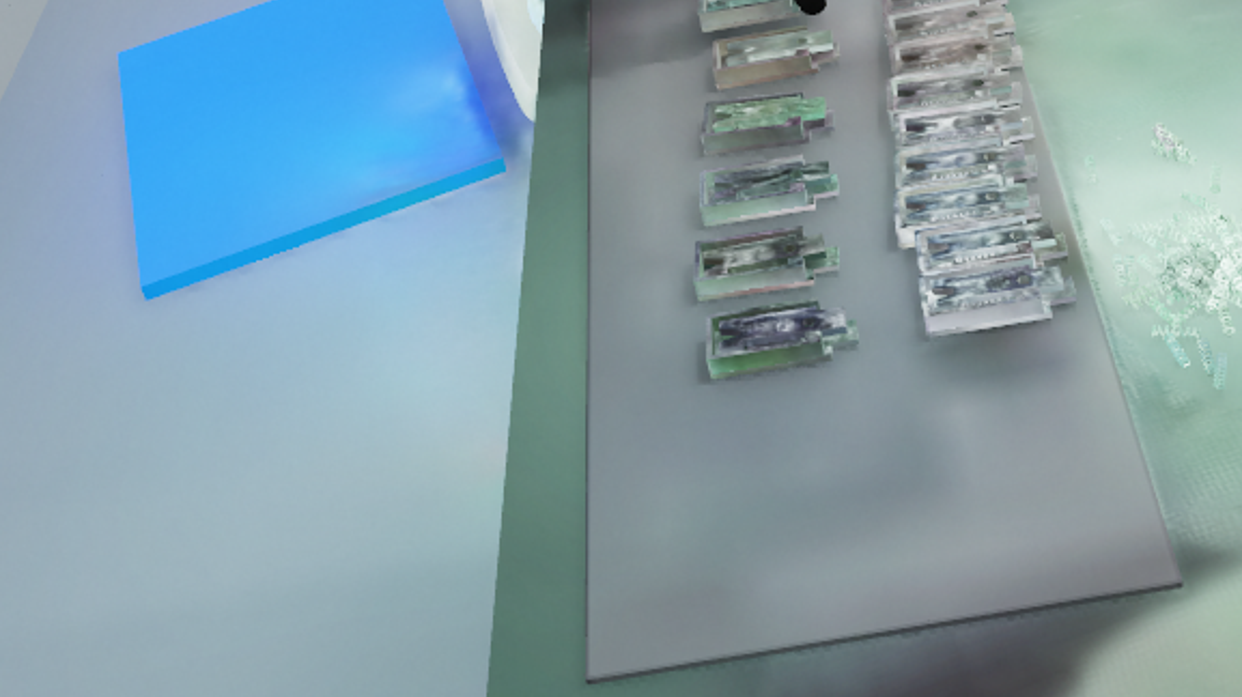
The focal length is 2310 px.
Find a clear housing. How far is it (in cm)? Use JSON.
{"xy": [993, 233], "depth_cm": 59.5}
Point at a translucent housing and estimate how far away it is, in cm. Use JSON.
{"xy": [763, 282], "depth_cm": 60.3}
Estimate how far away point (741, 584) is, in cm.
51.7
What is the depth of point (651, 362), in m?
0.592
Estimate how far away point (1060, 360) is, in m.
0.558
